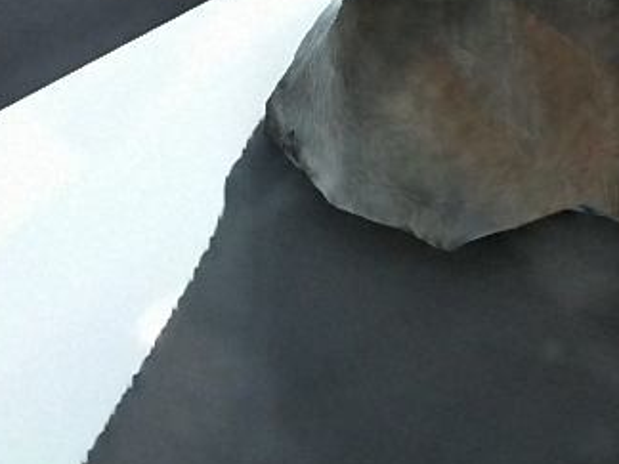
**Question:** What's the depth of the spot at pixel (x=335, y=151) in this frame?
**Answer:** Maybe 18.7 cm.

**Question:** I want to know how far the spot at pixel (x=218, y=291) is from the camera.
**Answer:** Approximately 20.2 cm.

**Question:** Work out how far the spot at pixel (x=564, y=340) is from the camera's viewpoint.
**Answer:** I'd say 18.2 cm.

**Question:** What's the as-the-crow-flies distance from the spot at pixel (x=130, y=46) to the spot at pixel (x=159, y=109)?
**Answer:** Roughly 2.3 cm in a straight line.

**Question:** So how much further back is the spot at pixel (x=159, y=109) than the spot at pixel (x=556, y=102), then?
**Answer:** My estimate is 6.0 cm.

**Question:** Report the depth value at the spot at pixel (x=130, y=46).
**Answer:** The camera is 24.7 cm from the spot at pixel (x=130, y=46).

